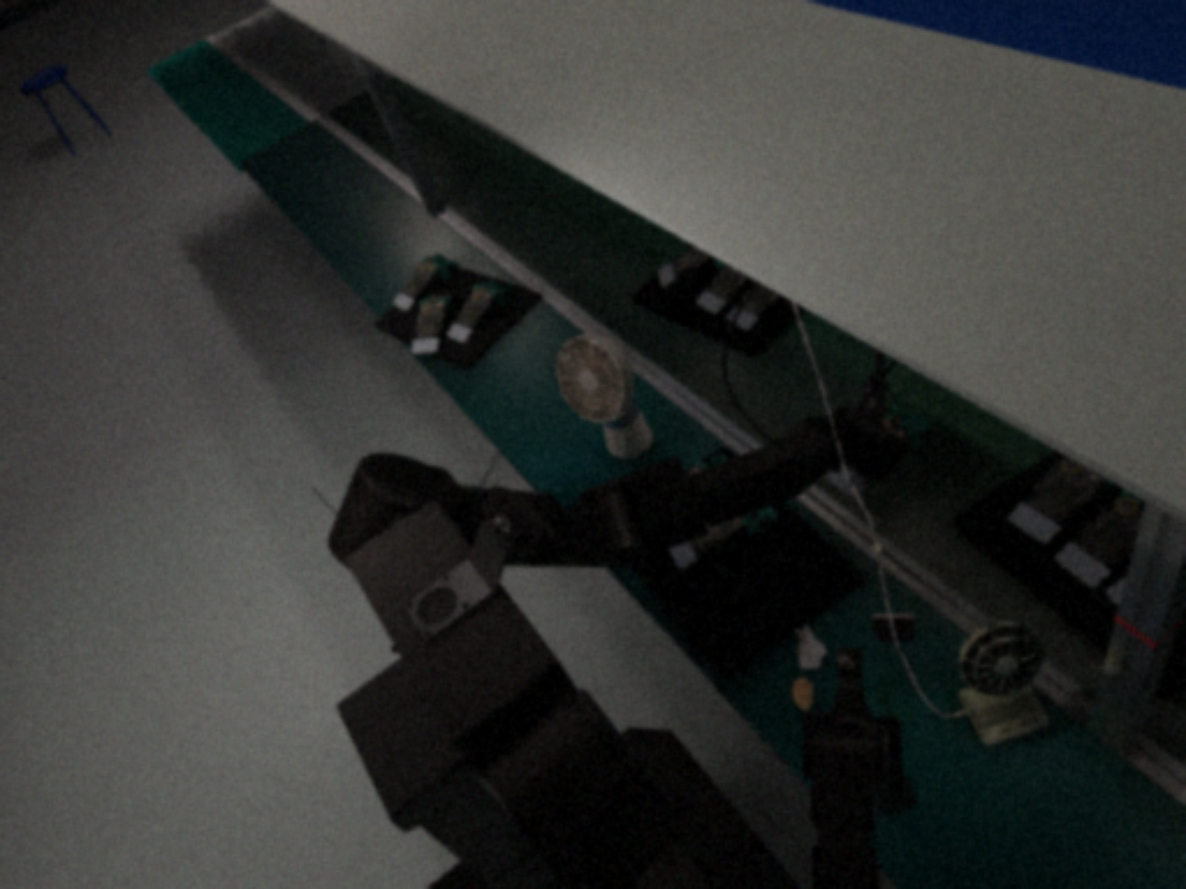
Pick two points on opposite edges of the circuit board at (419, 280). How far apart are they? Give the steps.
Actual size ≈ 16.6 cm
Opposite edges: (394, 301), (448, 259)
Size in the image = √((448 − 394)² + (301 − 259)²) = 68 px
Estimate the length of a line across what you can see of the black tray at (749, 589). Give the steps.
Actual size ≈ 25.5 cm
Opposite edges: (678, 622), (813, 530)
Size in the image = √((813 − 678)² + (622 − 530)²) = 163 px
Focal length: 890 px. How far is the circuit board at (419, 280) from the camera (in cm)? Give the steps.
Depth = focal length × actual size / size in the image = 890 × 16.6 / 68 = 217.3 cm
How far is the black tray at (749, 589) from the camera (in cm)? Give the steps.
Depth = focal length × actual size / size in the image = 890 × 25.5 / 163 = 139.2 cm
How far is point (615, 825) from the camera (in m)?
0.70
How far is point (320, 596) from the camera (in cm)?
255.2
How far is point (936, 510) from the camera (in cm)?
135.4
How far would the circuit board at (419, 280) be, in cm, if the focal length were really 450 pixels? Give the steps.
Depth = focal length × actual size / size in the image = 450 × 16.6 / 68 = 109.9 cm
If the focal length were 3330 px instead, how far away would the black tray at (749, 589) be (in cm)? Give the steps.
Depth = focal length × actual size / size in the image = 3330 × 25.5 / 163 = 521.0 cm
